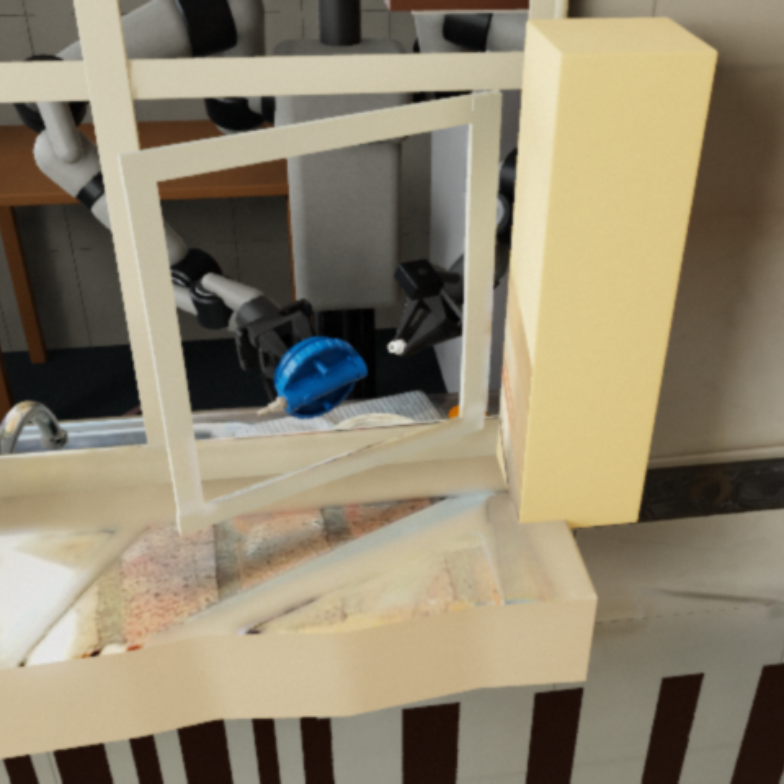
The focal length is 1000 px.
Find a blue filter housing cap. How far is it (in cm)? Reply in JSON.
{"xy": [317, 360], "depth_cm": 116.5}
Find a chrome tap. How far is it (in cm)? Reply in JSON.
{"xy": [33, 410], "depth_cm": 92.7}
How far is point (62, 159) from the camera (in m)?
1.232
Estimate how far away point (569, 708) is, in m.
1.056
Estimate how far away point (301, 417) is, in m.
1.198
